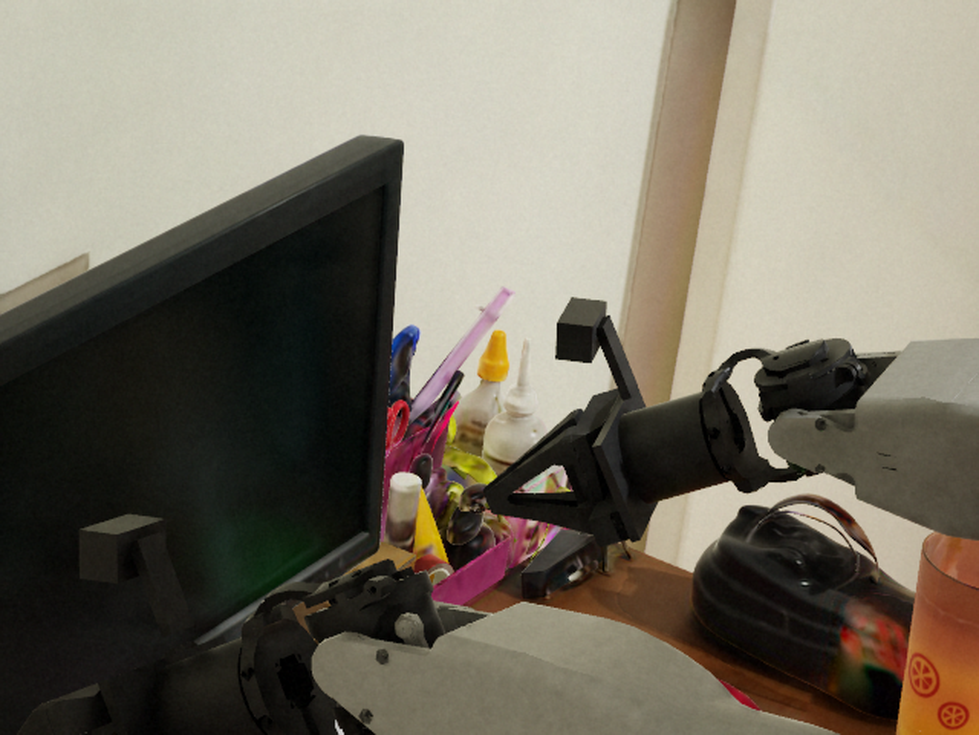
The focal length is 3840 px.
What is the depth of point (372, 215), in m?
2.247
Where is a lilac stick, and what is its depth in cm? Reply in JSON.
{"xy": [471, 333], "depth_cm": 251.0}
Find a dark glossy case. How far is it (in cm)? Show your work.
Position in the image: (767, 596)
Edges: (781, 671), (857, 522)
Apparent size = √((857 - 781)² + (671 - 522)²) = 167 px
Physical size ≈ 11.1 cm
Distance from the camera = focal length × physical size / apparent size = 3840 × 11.1 / 167 = 255.2 cm
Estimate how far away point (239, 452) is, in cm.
218.9
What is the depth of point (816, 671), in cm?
246.2
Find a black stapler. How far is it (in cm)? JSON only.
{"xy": [545, 567], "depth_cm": 252.4}
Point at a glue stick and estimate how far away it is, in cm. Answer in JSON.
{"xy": [396, 521], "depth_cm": 244.1}
